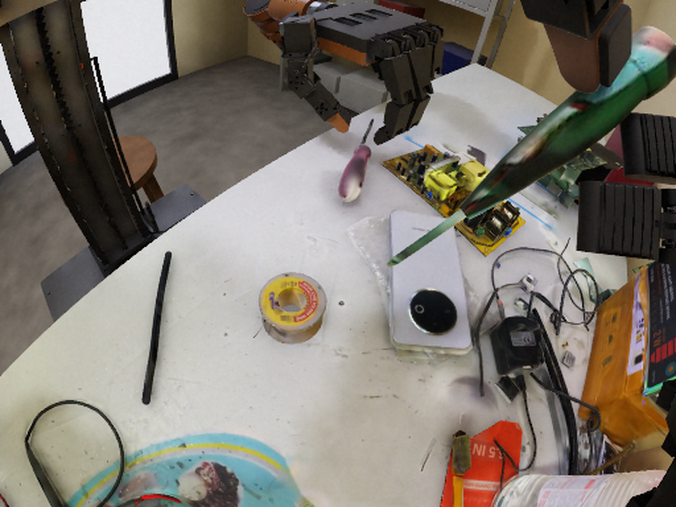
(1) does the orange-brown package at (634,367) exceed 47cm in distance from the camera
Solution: no
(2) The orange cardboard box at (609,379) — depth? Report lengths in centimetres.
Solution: 23.0cm
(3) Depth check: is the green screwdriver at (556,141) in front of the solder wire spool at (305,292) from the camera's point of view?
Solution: yes
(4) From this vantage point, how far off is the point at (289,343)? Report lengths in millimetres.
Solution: 272mm
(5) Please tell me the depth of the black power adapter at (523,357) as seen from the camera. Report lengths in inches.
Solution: 10.1in
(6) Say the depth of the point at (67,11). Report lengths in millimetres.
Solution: 273mm
